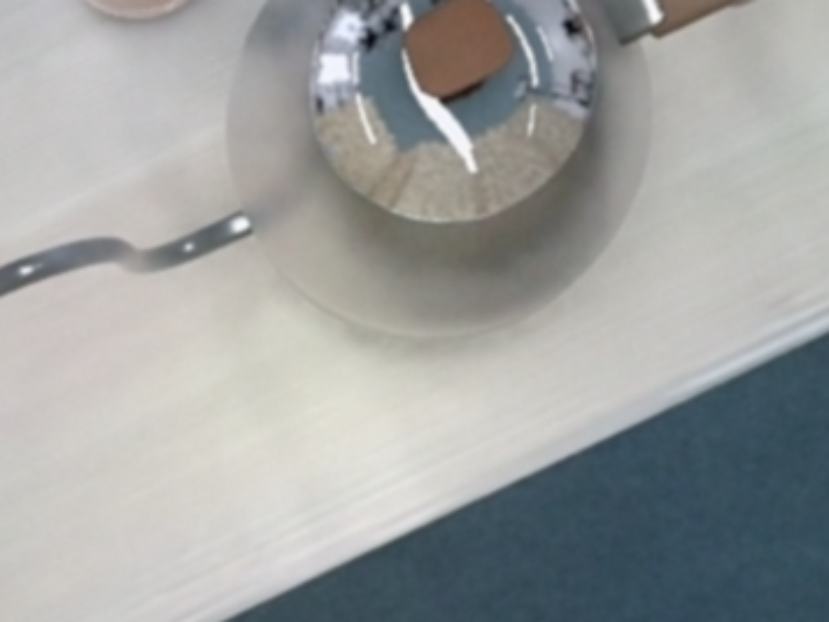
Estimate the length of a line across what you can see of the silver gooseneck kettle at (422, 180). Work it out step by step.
Actual size ≈ 13.2 cm
Opposite edges: (263, 8), (542, 309)
Size in the image = sqrt((542 - 263)^2 + (309 - 8)^2) = 410 px
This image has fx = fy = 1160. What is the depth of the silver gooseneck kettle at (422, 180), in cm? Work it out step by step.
Distance = focal length * actual size / size in the image = 1160 * 13.2 / 410 = 37.3 cm
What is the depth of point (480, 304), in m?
0.365
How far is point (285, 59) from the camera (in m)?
0.331
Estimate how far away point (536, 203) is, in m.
0.319
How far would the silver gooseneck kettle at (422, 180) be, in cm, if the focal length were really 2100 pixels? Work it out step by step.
Distance = focal length * actual size / size in the image = 2100 * 13.2 / 410 = 67.6 cm
